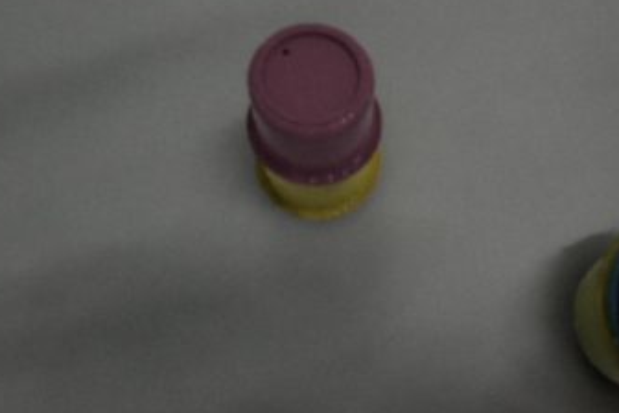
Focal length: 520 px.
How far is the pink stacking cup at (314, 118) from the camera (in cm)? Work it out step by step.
Physical span ≈ 6.3 cm
Opposite edges: (314, 23), (314, 185)
Span in pixels = 185 - 23 = 162 px
Distance = focal length · physical span / span in pixels = 520 · 6.3 / 162 = 20.2 cm
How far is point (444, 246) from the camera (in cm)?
26.2
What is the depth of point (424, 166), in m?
0.271
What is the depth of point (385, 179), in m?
0.269
